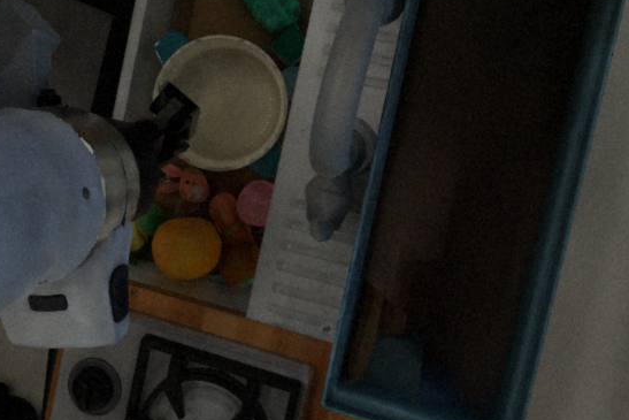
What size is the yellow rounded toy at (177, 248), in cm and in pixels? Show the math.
True size ≈ 6.4 cm
Edge pixels: (151, 248), (220, 248)
Size in the image = 220 - 151 = 69 px
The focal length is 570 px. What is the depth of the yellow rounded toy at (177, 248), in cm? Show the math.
Depth = focal length · true size / size in the image = 570 · 6.4 / 69 = 52.9 cm
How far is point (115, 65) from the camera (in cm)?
107.9
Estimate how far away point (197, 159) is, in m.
0.54
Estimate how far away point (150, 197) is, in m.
0.36
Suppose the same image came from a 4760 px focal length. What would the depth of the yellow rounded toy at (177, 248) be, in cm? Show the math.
Depth = focal length · true size / size in the image = 4760 · 6.4 / 69 = 441.5 cm
